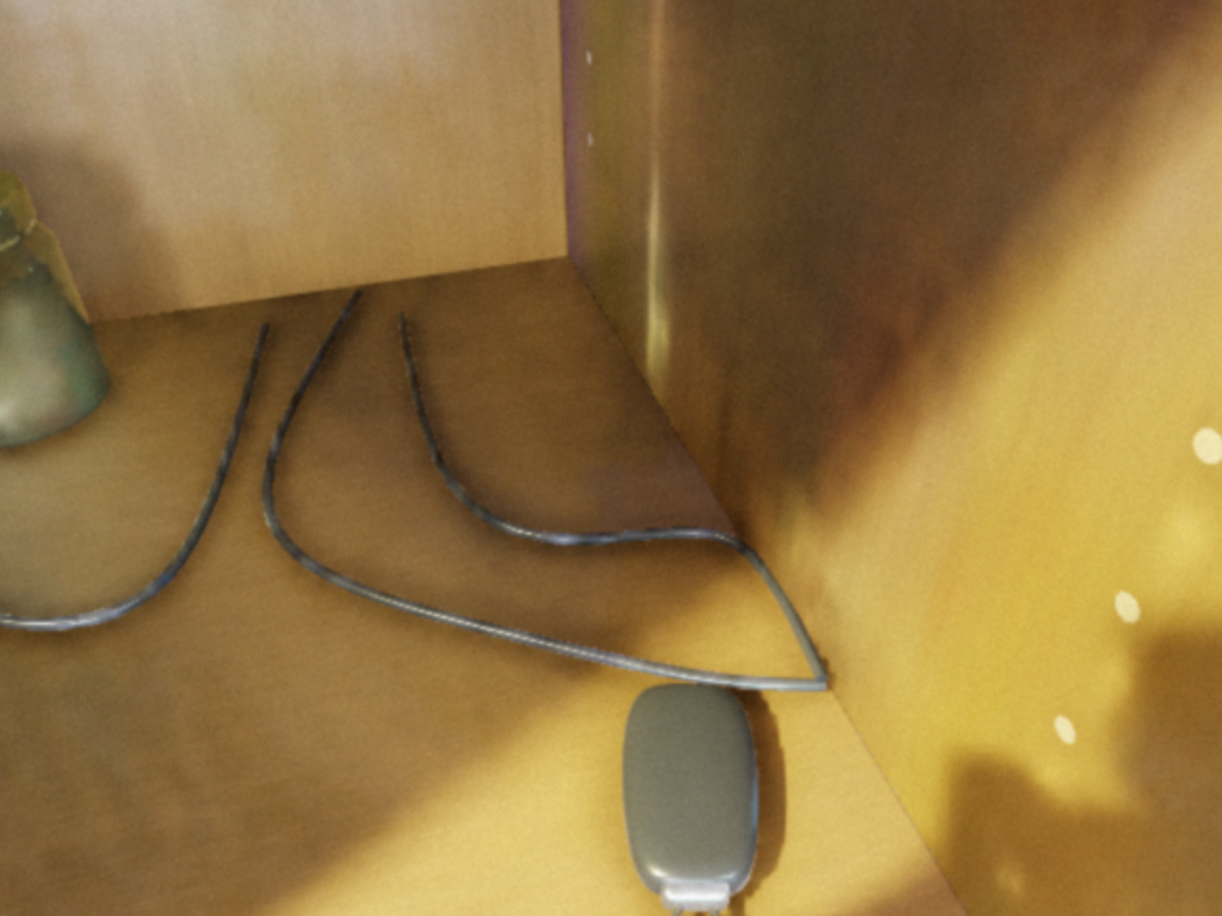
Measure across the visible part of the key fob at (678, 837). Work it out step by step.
Real size ≈ 3.0 cm
Opposite edges: (627, 837), (758, 837)
Size in pixels = 758 - 627 = 131 px
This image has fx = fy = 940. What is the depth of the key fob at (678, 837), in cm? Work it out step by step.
Depth = focal length · real size / size in pixels = 940 · 3.0 / 131 = 21.5 cm
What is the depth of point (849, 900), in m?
0.21
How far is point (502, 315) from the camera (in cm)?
41.0
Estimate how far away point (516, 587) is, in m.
0.29
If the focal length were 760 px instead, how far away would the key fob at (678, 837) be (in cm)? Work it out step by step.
Depth = focal length · real size / size in pixels = 760 · 3.0 / 131 = 17.4 cm
